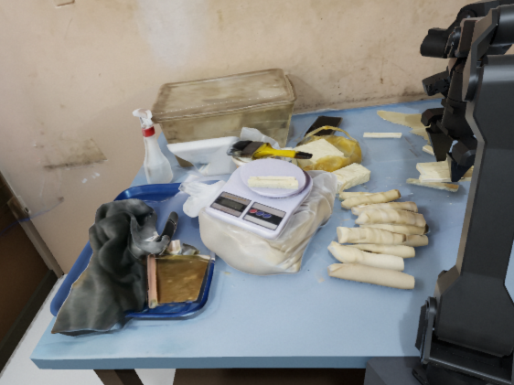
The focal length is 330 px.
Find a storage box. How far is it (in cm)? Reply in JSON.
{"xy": [262, 86], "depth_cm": 97.7}
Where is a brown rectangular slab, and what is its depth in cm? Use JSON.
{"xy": [170, 281], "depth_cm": 62.4}
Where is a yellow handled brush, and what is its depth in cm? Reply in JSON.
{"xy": [254, 151], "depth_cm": 79.6}
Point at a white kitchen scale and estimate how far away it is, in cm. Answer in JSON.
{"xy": [235, 199], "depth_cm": 66.0}
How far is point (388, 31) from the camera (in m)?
1.029
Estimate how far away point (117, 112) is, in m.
1.261
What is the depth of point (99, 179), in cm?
144.9
